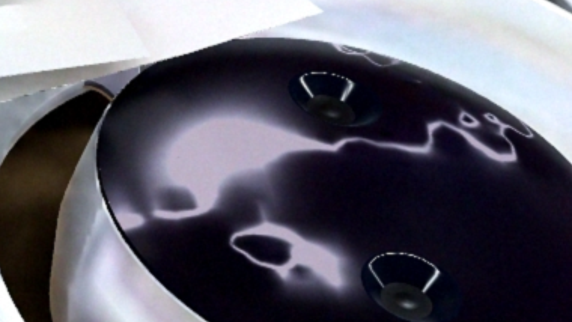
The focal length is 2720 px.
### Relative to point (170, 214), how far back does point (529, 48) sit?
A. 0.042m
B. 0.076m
B

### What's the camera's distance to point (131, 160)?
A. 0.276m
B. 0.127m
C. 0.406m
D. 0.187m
C

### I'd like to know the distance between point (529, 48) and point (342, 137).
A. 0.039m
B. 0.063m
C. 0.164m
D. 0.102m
B

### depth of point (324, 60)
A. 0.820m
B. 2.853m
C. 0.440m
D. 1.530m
C

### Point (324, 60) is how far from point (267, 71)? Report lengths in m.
0.012m

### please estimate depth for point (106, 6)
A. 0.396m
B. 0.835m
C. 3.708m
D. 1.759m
A

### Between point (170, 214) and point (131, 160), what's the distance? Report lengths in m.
0.013m

